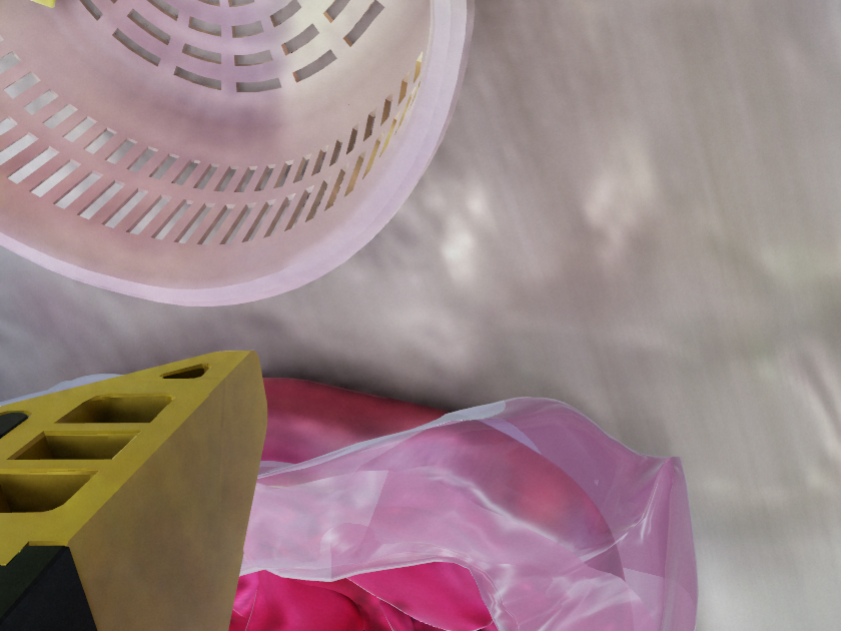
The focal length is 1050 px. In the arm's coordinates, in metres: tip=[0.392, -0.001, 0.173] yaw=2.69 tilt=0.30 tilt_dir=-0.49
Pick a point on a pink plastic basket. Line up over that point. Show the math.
Pink plastic basket: pixel (316, 109)
Spot straight below the gripper: (725, 21)
Error right in the image ≈ -0.125 m
Error up in the image ≈ -0.041 m
Image right, in the arm's axes = (cos(yaw), sin(yaw)) = (cos(2.69), sin(2.69)) = (-0.900, 0.436)
Image up, in the arm's axes = (-sin(yaw), cos(yaw)) = (-0.436, -0.900)
Move = error right * image right + error up * image up = -0.125 * (-0.900, 0.436) + (-0.041) * (-0.436, -0.900) = (0.130, -0.018) m
Goal = tip + move = (0.392, -0.001) + (0.130, -0.018) = (0.522, -0.019) m
Length of the move = sqrt(0.130^2 + (-0.018)^2) = 0.131 m
Lined up before moving (within 0.02 m)? 0.131 >= 0.02, so no
